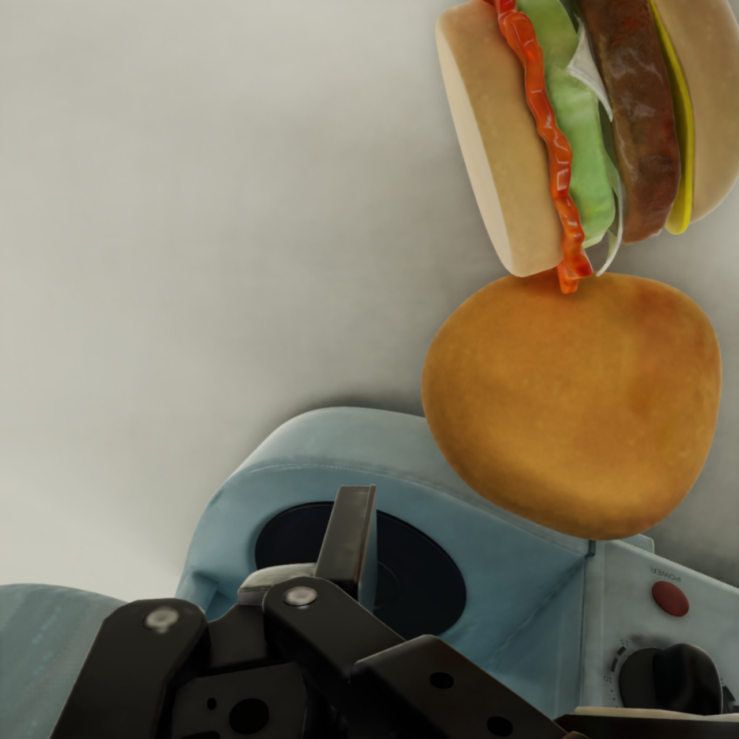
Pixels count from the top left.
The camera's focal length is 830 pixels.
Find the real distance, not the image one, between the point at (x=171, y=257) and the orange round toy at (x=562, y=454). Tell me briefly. They're about 16.8 centimetres apart.
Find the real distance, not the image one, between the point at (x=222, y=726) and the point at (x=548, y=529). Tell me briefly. They're about 20.7 centimetres apart.
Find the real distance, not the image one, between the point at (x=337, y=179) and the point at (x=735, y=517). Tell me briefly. They're about 19.4 centimetres apart.
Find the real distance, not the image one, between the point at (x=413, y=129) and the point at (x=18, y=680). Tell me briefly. They're about 18.3 centimetres apart.
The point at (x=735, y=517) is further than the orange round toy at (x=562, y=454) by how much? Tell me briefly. Just about 10.7 centimetres.
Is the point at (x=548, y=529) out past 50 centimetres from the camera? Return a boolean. false
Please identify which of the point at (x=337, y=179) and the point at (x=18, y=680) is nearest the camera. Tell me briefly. Closer: the point at (x=18, y=680)
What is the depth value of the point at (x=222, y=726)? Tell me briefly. Somewhere near 9.4 centimetres.
